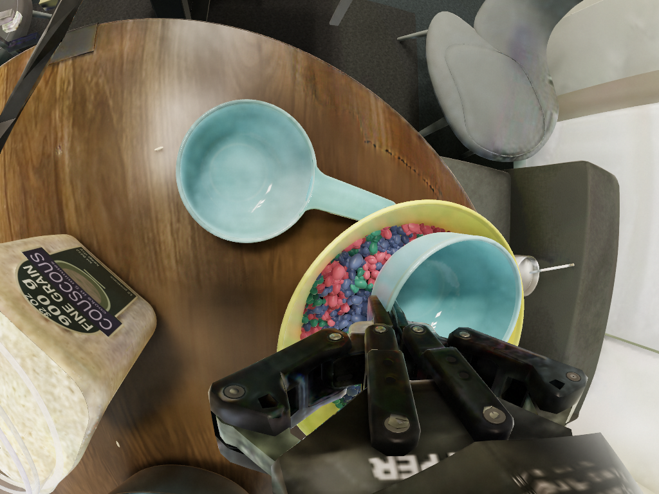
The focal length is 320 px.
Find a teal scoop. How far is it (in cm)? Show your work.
Location: (264, 168)
Endpoints: (229, 240), (311, 143)
Size in pixels = sqrt((311 - 229)**2 + (240 - 143)**2) = 127 px
True size ~ 7.4 cm
Distance from the camera = focal length * true size / size in pixels = 320 * 7.4 / 127 = 18.6 cm
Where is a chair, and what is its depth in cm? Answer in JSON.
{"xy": [515, 85], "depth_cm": 100.4}
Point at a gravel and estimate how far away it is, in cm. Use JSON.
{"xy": [348, 281], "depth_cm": 19.7}
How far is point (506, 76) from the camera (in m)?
0.988
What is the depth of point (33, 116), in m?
0.156
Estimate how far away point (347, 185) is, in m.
0.202
